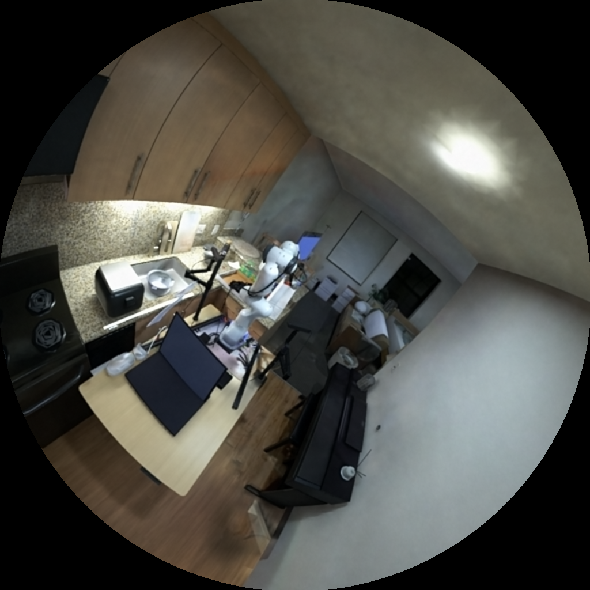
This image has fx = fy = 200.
Operator: What's the distance to the cabinet door at <230, 90> from the camera position?
Robot: 66.8 cm.
Operator: Find the depth of the laptop computer at <176, 385>.
Robot: Approximately 88.0 cm.
Operator: The point at <227, 459> or the countertop appliance at <118, 292>: which one is nearer the camera?
Robot: The countertop appliance at <118, 292> is nearer the lens.
Operator: Can you tell how far the point at <483, 233> is from the camera?
Robot: It's 89.1 cm away.
Operator: camera to the point at <464, 438> distance pls
Robot: It's roughly 55.3 cm from the lens.
Operator: Give me the direct distance from the cabinet door at <230, 90> to the point at <374, 394>.
Robot: Roughly 253.8 cm in a straight line.
Operator: Tell me the distance between the laptop computer at <176, 385> and the countertop appliance at <118, 292>.
Robot: Somewhere around 56.9 cm.
